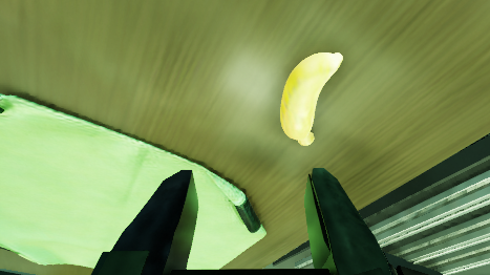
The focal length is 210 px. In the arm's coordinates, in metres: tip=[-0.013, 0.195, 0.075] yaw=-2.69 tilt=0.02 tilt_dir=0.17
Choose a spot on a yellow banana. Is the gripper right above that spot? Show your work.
Yellow banana: pixel (294, 121)
Spot straight below the gripper: (253, 119)
Error right in the picture ≈ 0.023 m
Error up in the picture ≈ 0.015 m
Picture right, in the arm's axes = (cos(yaw), sin(yaw)) = (cos(-2.69), sin(-2.69)) = (-0.900, -0.436)
Picture up, in the arm's axes = (-sin(yaw), cos(yaw)) = (0.436, -0.900)
Move = error right * picture right + error up * picture up = 0.023 * (-0.900, -0.436) + 0.015 * (0.436, -0.900) = (-0.014, -0.024) m
New position = tip + move = (-0.013, 0.195) + (-0.014, -0.024) = (-0.027, 0.171) m
Distance to move = sqrt((-0.014)^2 + (-0.024)^2) = 0.028 m
Lined up (within 0.02 m)? 0.028 >= 0.02, so no
